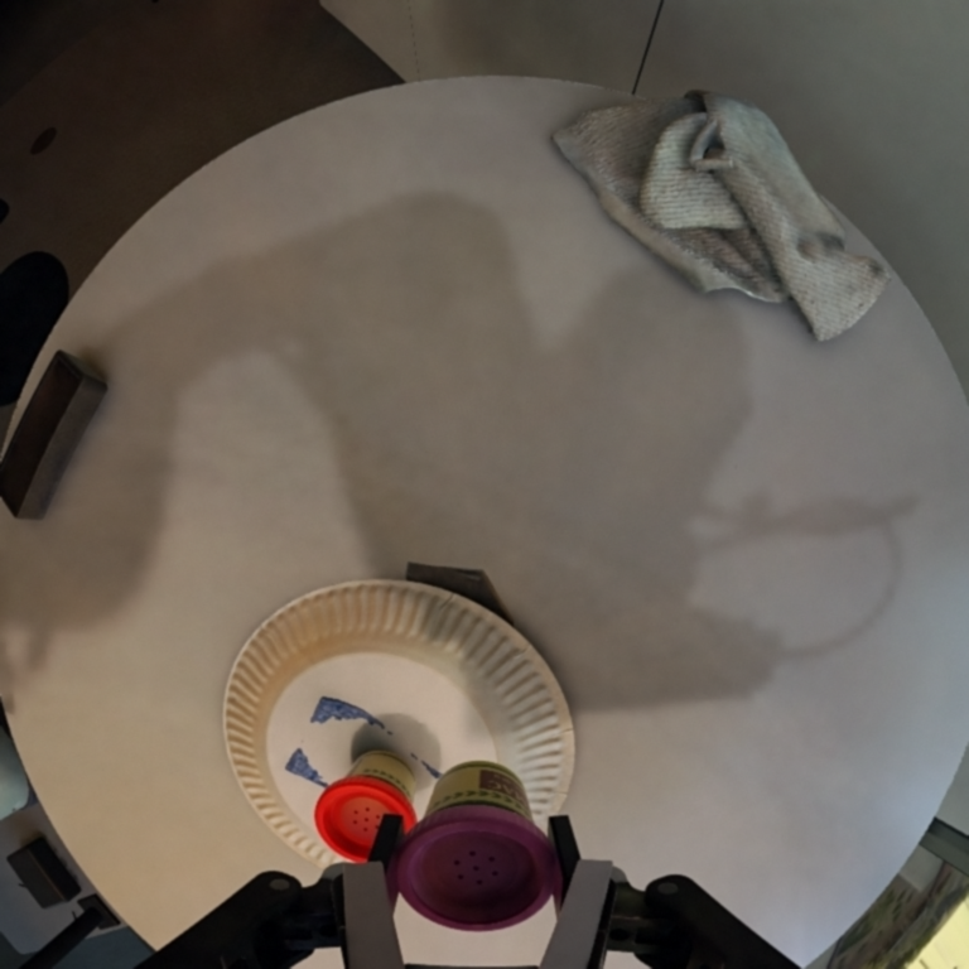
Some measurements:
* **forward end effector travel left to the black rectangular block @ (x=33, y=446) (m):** 0.104
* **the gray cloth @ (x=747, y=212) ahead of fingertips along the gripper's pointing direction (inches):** 3.4
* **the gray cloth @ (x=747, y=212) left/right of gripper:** right
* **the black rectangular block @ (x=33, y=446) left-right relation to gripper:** left
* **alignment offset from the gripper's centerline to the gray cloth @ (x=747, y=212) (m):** right by 0.173, up by 0.309
